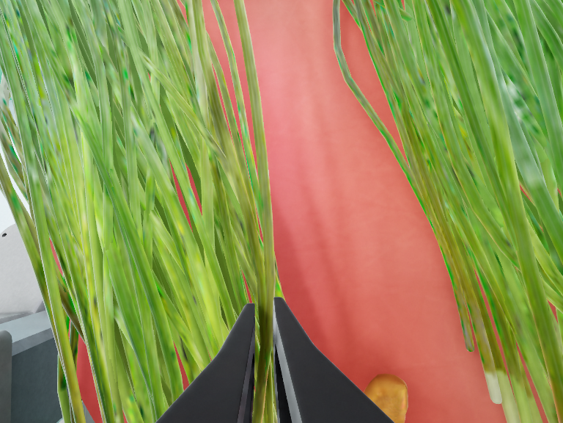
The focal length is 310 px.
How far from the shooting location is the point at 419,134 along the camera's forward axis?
161mm

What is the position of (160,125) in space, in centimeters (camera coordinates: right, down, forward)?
(-5.4, -3.8, 13.6)

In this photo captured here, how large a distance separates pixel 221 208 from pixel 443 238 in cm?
11.2

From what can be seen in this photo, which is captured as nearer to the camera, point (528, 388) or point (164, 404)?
point (164, 404)

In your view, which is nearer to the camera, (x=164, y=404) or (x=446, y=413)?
(x=164, y=404)

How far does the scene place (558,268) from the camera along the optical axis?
0.481ft

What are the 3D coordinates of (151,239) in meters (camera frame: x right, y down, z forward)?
(-0.057, 0.012, 0.132)

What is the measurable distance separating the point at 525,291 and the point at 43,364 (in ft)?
1.53

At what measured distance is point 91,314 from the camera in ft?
0.41

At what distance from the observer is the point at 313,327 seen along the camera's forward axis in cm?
16.1

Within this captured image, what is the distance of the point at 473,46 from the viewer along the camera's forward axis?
0.13 metres

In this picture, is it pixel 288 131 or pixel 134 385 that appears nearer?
pixel 134 385

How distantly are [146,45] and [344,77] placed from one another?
101mm

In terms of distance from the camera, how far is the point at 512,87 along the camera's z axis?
15.0 centimetres

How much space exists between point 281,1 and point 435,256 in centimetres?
16.5

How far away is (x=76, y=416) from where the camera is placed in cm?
11.8

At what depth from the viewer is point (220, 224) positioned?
0.460 feet
